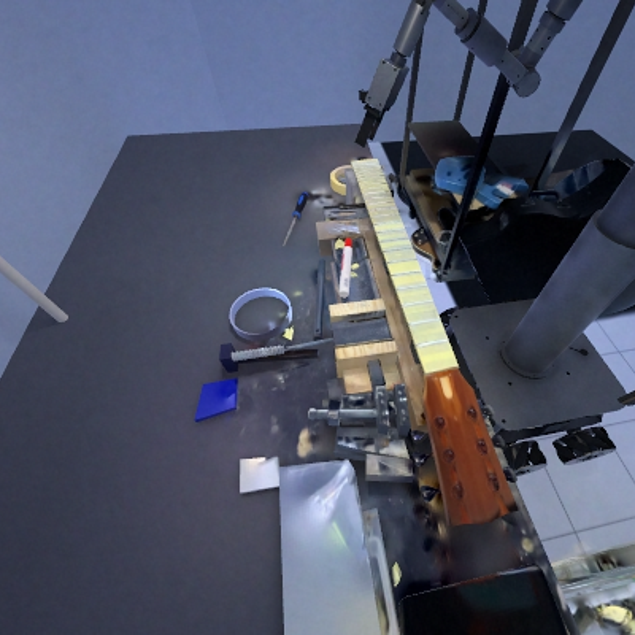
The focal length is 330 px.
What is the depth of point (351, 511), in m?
0.366
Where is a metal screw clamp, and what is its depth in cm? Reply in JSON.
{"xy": [394, 416], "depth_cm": 43.5}
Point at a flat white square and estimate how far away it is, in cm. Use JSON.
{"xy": [262, 475], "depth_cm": 40.7}
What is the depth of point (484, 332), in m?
1.233
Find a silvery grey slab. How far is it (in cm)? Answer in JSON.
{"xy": [337, 588], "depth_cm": 32.7}
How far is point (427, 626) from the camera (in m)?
0.326
